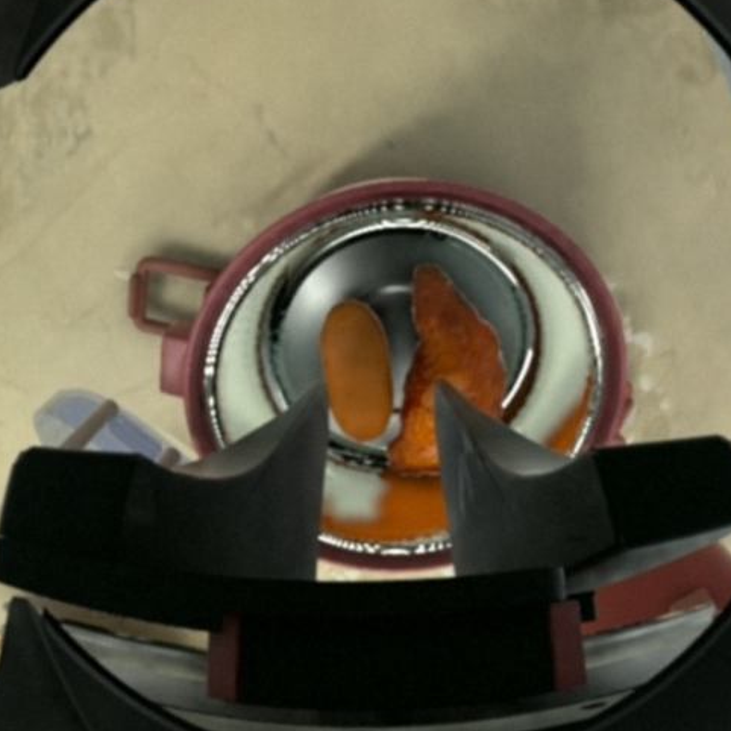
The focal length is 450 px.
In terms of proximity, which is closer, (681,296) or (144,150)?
(144,150)

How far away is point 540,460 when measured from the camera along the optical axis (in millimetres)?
74

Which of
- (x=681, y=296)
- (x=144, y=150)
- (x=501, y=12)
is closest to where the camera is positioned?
(x=501, y=12)

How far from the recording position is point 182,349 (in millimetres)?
125

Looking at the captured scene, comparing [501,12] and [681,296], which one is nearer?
[501,12]

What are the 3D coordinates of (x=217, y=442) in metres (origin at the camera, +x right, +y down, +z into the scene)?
(-0.051, 0.026, 0.145)

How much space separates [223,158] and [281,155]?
0.076 feet

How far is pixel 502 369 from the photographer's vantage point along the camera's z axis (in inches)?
6.71

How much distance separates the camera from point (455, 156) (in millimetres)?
156

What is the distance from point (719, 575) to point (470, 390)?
0.609 ft

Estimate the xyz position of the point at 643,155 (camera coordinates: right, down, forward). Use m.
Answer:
(0.118, -0.092, 0.150)

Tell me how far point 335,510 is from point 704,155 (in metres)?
0.23

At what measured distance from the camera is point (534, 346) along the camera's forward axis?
0.595 ft

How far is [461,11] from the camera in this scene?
0.13 meters

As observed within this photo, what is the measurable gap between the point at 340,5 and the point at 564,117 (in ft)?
0.32

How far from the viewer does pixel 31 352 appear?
7.52 inches

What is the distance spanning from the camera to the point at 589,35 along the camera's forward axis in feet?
0.42
